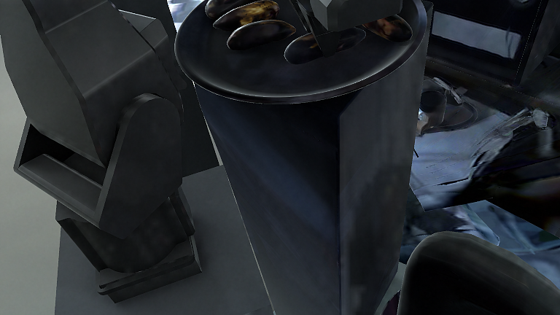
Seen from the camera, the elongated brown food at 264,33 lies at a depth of 19.3 inches.
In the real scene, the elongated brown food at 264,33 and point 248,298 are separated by 12.6 inches, point to point.
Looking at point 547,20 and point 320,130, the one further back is point 547,20.
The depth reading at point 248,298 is 10.8 inches.
